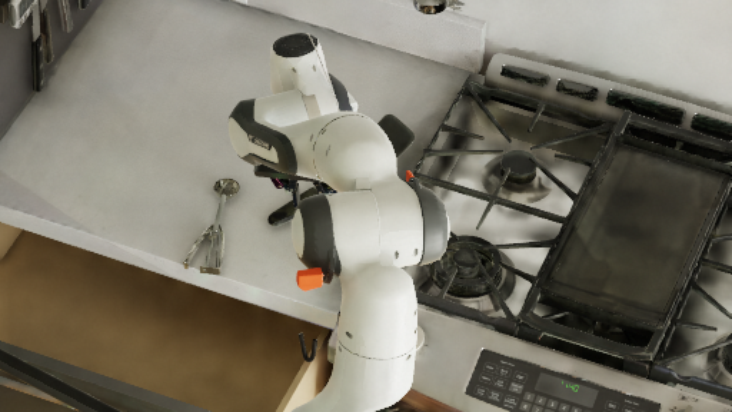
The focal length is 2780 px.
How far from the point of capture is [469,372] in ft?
14.122

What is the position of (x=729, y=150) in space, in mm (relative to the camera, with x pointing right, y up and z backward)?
(603, 91, -4599)

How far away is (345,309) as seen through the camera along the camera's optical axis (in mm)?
3787

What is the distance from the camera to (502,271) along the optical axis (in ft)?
14.772

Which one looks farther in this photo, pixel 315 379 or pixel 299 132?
pixel 315 379

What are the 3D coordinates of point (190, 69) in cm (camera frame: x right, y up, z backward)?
(-30.2, 23.6, -479.3)

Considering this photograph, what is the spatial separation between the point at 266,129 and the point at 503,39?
2.752ft

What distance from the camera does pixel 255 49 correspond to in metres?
4.836

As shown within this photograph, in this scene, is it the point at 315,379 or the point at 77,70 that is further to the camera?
the point at 77,70

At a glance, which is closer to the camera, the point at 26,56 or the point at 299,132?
the point at 299,132

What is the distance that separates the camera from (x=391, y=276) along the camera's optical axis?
12.355 ft

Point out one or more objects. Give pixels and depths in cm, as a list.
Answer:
- griddle [609,276]: 439.0 cm
- metal scoop [226,192]: 457.7 cm

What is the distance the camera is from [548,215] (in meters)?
4.507

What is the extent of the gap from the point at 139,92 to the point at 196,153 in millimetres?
181

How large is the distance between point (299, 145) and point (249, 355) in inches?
27.85

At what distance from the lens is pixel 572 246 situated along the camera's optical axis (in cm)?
443.5

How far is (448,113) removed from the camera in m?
4.670

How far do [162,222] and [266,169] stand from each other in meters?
0.334
